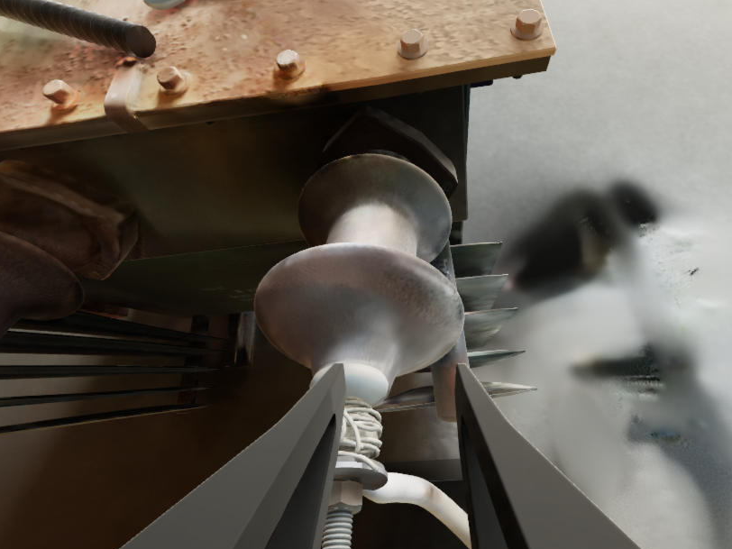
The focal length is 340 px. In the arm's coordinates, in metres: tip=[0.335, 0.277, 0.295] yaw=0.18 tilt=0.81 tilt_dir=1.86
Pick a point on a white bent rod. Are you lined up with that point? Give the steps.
White bent rod: at (418, 494)
Spot straight below the gripper: (439, 372)
Error right in the picture ≈ -0.004 m
Error up in the picture ≈ -0.062 m
Picture right, in the arm's axes = (cos(yaw), sin(yaw)) = (cos(0.18), sin(0.18)) = (0.984, 0.179)
Picture up, in the arm's axes = (-sin(yaw), cos(yaw)) = (-0.179, 0.984)
Move = error right · picture right + error up · picture up = -0.004 · (0.984, 0.179) + (-0.062) · (-0.179, 0.984) = (0.007, -0.062) m
New position = tip + move = (0.335, 0.277) + (0.007, -0.062) = (0.342, 0.215) m
Length of the move = √(0.007² + (-0.062)²) = 0.062 m
Lined up (within 0.02 m)? 0.062 ≥ 0.02, so no
